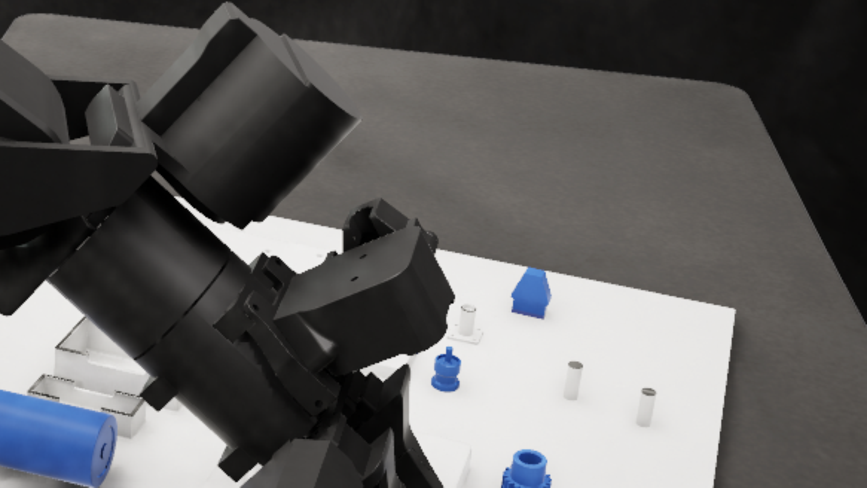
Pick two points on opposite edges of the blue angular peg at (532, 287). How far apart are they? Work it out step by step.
Physical size ≈ 2.8 cm
Edges: (526, 315), (537, 269)
Apparent size = √((537 − 526)² + (315 − 269)²) = 47 px
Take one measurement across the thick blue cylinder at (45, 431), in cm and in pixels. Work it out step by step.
Physical size ≈ 3.3 cm
Edges: (35, 474), (52, 402)
Apparent size = √((52 − 35)² + (474 − 402)²) = 74 px
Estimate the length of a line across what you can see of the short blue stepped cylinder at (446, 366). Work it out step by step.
Physical size ≈ 2.4 cm
Edges: (444, 392), (448, 346)
Apparent size = √((448 − 444)² + (392 − 346)²) = 46 px
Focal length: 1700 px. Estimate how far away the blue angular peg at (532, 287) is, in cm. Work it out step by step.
Depth = focal length × physical size ÷ apparent size = 1700 × 2.8 ÷ 47 = 101.3 cm
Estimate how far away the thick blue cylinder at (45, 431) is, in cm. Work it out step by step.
Depth = focal length × physical size ÷ apparent size = 1700 × 3.3 ÷ 74 = 75.8 cm
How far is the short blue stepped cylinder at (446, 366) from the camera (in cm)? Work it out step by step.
Depth = focal length × physical size ÷ apparent size = 1700 × 2.4 ÷ 46 = 88.7 cm
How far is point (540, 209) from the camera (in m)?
1.12
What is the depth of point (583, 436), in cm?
84.3
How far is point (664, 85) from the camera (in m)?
1.37
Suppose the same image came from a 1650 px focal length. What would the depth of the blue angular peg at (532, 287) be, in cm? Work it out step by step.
Depth = focal length × physical size ÷ apparent size = 1650 × 2.8 ÷ 47 = 98.3 cm
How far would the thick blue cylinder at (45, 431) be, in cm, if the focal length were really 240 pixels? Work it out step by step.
Depth = focal length × physical size ÷ apparent size = 240 × 3.3 ÷ 74 = 10.7 cm
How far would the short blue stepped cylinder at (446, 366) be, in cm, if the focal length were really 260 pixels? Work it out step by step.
Depth = focal length × physical size ÷ apparent size = 260 × 2.4 ÷ 46 = 13.6 cm
